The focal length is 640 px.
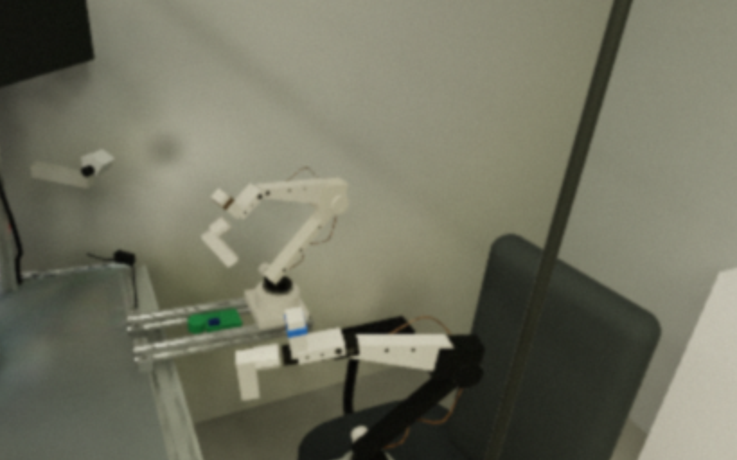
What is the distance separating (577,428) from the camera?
4.202 ft

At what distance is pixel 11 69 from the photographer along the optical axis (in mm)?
1265

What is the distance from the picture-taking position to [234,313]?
1.543 m

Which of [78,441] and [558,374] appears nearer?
[78,441]

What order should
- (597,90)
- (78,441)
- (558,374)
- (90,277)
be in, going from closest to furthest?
1. (597,90)
2. (78,441)
3. (558,374)
4. (90,277)

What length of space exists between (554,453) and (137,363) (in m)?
0.895

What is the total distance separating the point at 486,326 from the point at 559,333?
20.2cm

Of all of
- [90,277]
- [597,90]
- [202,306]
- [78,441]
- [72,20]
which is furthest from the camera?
[90,277]

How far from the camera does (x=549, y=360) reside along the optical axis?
4.271 feet

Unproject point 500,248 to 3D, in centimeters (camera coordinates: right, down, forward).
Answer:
(28.4, 4.0, 134.9)

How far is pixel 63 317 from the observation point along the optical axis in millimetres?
1500

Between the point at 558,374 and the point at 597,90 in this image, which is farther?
the point at 558,374

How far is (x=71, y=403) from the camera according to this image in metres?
1.278

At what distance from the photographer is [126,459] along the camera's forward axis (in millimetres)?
1179

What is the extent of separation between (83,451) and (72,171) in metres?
0.643

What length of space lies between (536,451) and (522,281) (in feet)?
1.283

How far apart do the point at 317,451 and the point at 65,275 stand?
754mm

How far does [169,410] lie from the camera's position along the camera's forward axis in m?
1.292

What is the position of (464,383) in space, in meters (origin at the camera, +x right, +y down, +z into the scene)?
(0.156, 0.244, 1.015)

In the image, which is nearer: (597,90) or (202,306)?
(597,90)

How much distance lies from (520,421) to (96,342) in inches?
37.12

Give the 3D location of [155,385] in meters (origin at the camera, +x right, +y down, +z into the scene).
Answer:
(-0.433, 0.320, 1.361)

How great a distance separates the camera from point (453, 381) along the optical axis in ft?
3.336
